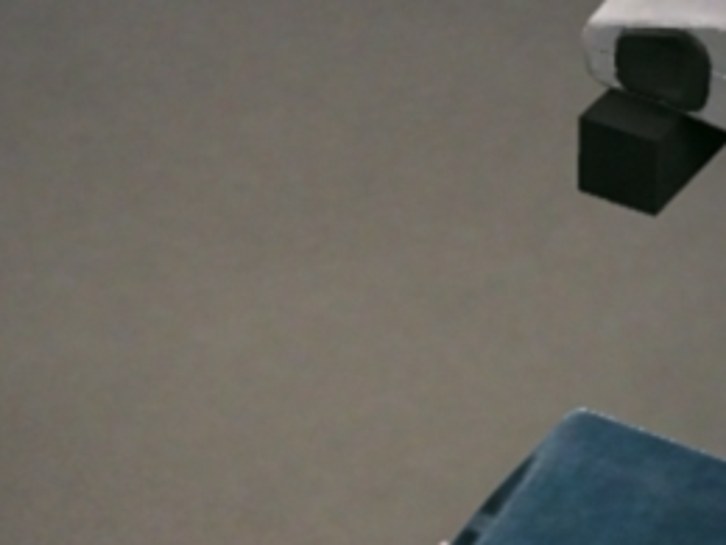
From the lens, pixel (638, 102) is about 583 mm away.
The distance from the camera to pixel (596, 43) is 580 mm.
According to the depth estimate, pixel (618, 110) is 581 mm from the camera.
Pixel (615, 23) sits 572 mm from the camera.
